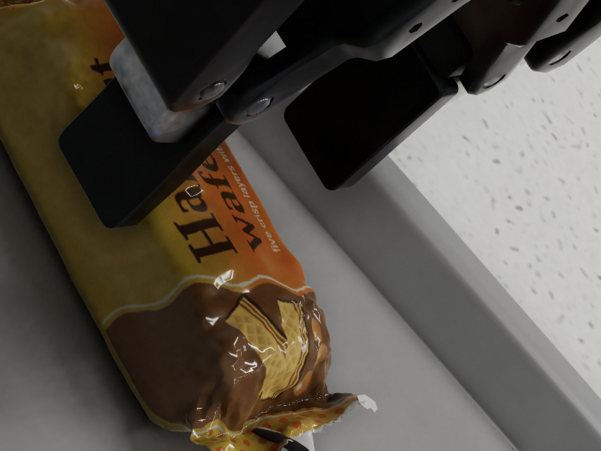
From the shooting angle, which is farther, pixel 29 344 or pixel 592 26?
pixel 592 26

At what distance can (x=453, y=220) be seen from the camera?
1.602 ft

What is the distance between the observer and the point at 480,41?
36.5 centimetres

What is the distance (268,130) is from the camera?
0.440 metres

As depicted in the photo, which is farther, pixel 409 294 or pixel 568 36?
pixel 409 294

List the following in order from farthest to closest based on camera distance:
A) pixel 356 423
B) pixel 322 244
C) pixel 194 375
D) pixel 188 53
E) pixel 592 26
pixel 322 244
pixel 356 423
pixel 592 26
pixel 194 375
pixel 188 53

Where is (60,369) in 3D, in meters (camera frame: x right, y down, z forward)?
(-0.047, 0.028, 0.359)

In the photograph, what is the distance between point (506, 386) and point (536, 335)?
1.5cm

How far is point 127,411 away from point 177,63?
0.097m

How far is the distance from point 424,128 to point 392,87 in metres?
0.122

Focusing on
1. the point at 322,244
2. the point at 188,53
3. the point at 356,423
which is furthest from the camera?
the point at 322,244

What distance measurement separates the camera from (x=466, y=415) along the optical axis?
43.9 cm

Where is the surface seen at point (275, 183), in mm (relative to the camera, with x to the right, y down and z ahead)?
(-6, -10, 440)

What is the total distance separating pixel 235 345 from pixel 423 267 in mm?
97

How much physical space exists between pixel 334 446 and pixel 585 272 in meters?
0.144

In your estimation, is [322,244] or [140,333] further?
[322,244]

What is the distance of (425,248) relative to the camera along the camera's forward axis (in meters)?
0.441

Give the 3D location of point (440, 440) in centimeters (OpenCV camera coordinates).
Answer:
(3.3, 5.0, 42.7)

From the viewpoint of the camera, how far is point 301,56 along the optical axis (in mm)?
310

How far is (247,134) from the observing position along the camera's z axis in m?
0.441

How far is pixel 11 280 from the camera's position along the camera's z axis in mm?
363

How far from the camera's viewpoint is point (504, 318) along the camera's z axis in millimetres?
443
